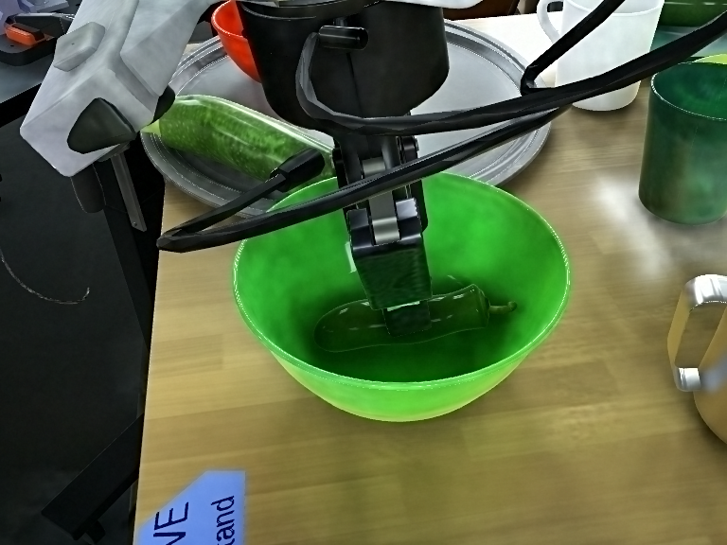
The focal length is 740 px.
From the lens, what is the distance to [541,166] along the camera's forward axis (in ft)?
1.758

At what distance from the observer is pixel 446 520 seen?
32.5 centimetres

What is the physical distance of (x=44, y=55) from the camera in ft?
2.266

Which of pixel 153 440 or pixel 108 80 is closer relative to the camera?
pixel 108 80

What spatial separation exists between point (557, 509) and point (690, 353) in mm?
128

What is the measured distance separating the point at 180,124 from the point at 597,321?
12.46 inches

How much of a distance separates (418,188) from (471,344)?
0.119 metres

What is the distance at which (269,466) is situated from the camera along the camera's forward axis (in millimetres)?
348

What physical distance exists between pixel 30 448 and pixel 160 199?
57.1cm

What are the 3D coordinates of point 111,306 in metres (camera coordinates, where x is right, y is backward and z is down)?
(-0.528, -1.546, 0.070)

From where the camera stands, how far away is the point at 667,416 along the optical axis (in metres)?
0.364

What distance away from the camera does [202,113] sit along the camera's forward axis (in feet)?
1.713

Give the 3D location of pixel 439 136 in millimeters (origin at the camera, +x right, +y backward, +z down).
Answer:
(58, -566, -104)

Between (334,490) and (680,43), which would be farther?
(334,490)

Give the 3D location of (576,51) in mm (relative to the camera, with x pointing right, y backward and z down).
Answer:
(163, -567, -170)

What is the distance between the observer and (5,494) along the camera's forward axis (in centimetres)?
121.1

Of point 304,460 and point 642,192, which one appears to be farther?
point 642,192

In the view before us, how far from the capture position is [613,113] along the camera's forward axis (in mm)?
591

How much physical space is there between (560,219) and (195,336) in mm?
247

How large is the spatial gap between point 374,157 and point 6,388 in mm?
1314

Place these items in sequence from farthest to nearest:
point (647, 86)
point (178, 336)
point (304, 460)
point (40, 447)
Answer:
point (40, 447), point (647, 86), point (178, 336), point (304, 460)

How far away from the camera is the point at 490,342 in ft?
1.271

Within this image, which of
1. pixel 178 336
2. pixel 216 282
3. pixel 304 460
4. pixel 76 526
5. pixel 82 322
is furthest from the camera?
pixel 82 322
